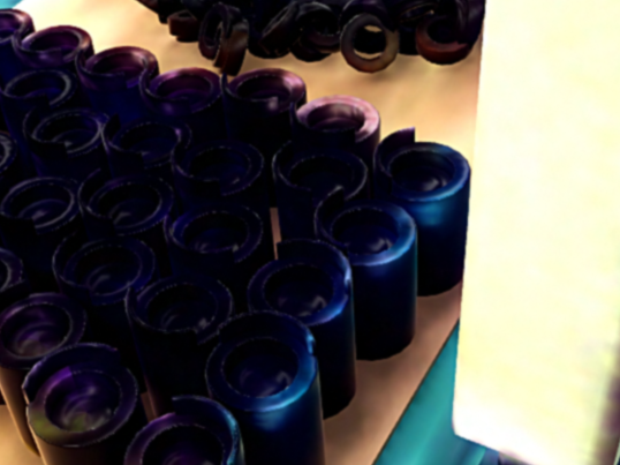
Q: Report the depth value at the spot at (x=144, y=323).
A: About 11.5 in from the camera.
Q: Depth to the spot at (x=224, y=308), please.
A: Looks like 11.6 in.
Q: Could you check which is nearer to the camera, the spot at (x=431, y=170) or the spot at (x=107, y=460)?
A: The closer one is the spot at (x=107, y=460).
